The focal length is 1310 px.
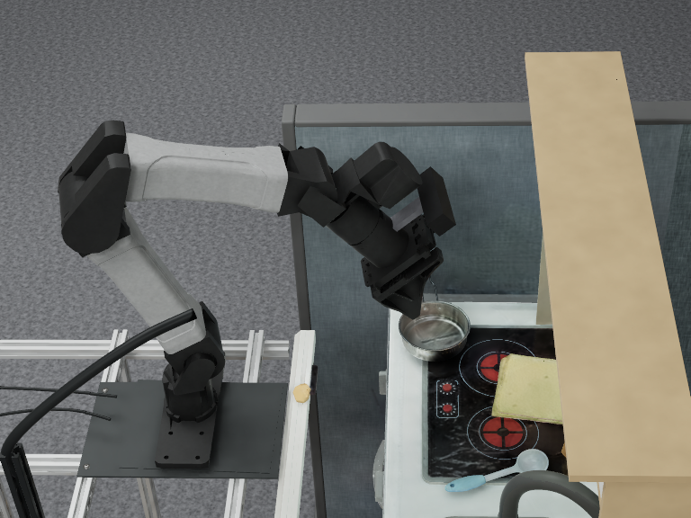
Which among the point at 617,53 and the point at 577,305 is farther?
the point at 617,53

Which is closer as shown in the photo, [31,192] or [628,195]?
[628,195]

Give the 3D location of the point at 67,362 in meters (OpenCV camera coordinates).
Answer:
(-0.574, 0.215, 2.710)

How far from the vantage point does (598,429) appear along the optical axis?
1127 millimetres

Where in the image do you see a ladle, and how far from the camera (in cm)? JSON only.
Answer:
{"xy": [534, 461], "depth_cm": 164.2}

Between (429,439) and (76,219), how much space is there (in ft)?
1.796

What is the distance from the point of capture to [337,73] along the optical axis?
346.7cm

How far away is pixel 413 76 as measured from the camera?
3.440 meters

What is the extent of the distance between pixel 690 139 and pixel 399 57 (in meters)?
1.817

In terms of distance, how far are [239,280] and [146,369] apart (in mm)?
316

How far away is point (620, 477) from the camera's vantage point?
109.1 centimetres

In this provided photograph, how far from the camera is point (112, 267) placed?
59.42 inches

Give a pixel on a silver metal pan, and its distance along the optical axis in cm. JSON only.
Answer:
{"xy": [436, 344], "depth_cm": 180.6}

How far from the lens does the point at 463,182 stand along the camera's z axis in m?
1.830

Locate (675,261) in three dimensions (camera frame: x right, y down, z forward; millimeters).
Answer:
(481, 3, 1911)

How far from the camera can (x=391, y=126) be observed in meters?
1.770

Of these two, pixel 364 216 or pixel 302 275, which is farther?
pixel 302 275

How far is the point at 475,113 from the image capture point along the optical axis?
1.769 metres

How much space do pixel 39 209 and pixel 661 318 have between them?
7.000 ft
